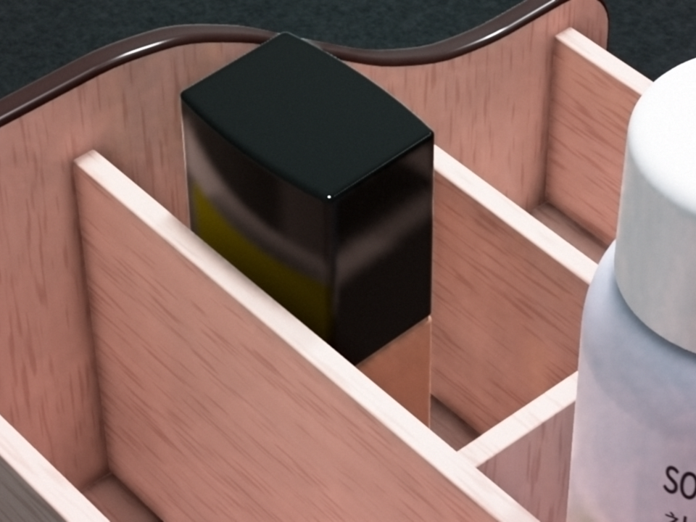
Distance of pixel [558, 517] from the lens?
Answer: ~42.9 cm
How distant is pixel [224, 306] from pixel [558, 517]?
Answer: ~7.3 cm
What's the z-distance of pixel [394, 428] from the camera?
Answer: ~37.5 cm
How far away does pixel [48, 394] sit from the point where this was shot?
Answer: ~45.1 cm
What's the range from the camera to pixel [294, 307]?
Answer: ~40.1 cm
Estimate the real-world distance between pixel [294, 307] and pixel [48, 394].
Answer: ~7.0 cm
